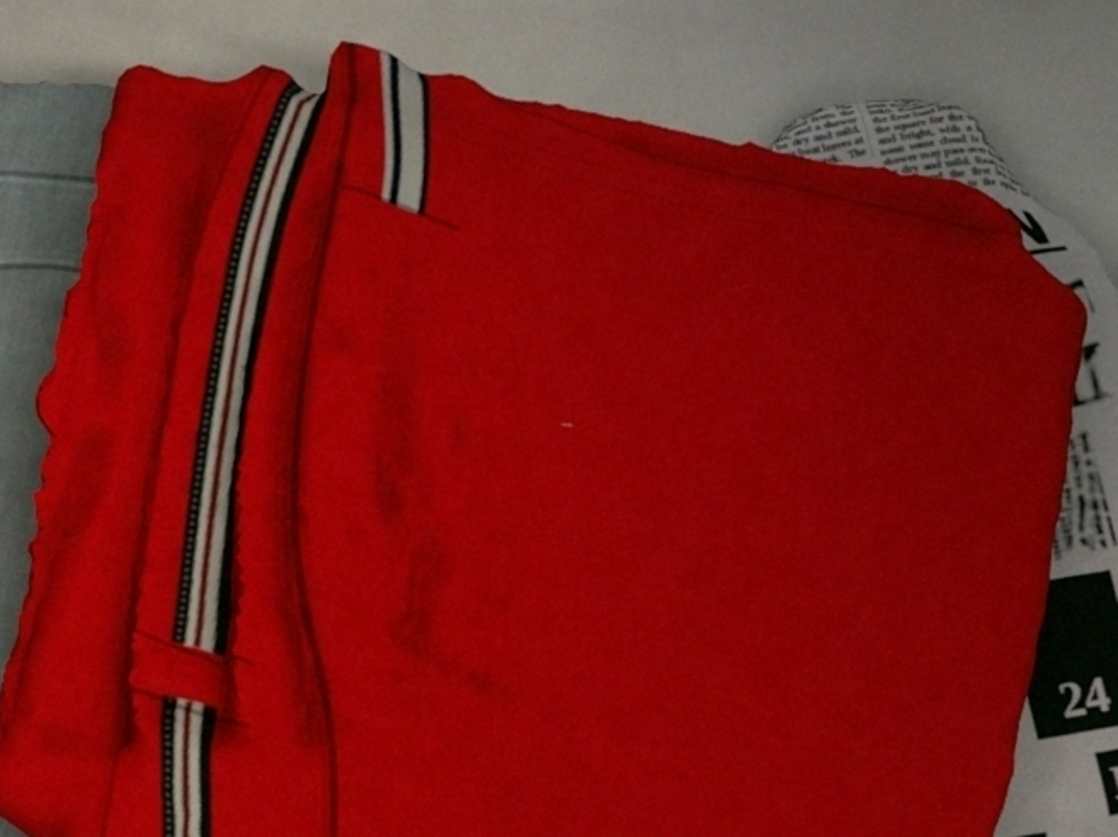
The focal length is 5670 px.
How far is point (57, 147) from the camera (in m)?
1.727
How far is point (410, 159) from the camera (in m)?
1.674
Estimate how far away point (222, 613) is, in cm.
163.3
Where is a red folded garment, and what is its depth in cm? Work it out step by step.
Position in the image: (441, 502)
Edge pixels: (40, 470), (1036, 647)
Span in pixels = √((1036 − 40)² + (647 − 470)²) = 1012 px
Physical span ≈ 29.7 cm
Depth = focal length × physical span / span in pixels = 5670 × 29.7 / 1012 = 166.4 cm
